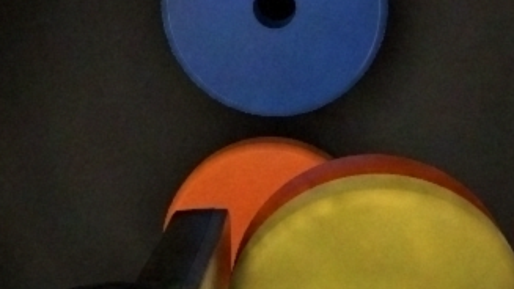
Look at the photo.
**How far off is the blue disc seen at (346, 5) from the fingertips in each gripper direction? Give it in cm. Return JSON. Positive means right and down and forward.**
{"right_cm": -0.2, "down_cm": -3.4, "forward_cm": 4.2}

